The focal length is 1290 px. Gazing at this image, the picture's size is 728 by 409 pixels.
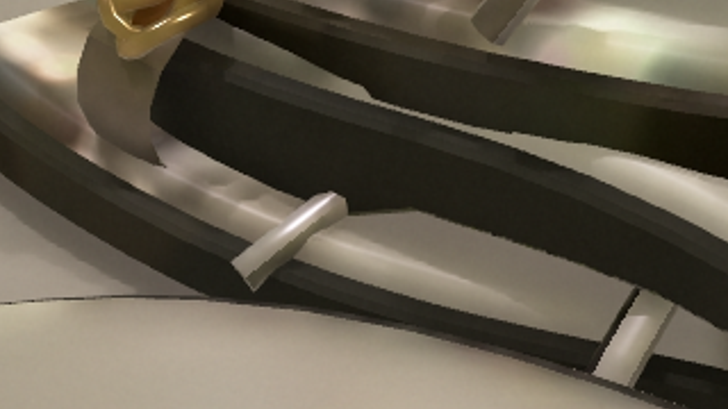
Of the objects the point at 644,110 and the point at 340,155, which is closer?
the point at 644,110

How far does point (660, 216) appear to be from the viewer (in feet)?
0.48

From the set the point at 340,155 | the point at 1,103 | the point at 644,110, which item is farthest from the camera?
the point at 1,103

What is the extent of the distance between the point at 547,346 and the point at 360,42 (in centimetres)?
4.5

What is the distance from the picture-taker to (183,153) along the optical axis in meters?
0.18

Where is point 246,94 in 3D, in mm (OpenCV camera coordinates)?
(-16, -15, 172)

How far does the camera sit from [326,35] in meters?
0.17

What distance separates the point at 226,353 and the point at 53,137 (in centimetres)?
8.0

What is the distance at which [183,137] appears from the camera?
0.19 metres

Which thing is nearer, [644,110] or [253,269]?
[644,110]

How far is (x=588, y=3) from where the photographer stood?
0.522ft

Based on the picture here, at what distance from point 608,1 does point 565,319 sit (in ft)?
0.13

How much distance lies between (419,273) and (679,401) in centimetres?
3.6

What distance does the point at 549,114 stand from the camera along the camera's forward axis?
15.3 centimetres

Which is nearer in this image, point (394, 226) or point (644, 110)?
point (644, 110)

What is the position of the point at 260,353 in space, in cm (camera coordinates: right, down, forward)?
(-1.0, 1.4, 12.3)

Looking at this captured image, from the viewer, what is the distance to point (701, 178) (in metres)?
0.15

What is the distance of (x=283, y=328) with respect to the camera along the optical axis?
12.6 cm

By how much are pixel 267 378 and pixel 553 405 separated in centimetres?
2.7

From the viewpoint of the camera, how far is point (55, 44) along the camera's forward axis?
0.21 metres

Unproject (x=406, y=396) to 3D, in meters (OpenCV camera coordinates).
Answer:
(0.004, 0.018, 0.119)

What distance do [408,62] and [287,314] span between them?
4.4cm

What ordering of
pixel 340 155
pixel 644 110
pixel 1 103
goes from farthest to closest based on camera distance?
pixel 1 103
pixel 340 155
pixel 644 110
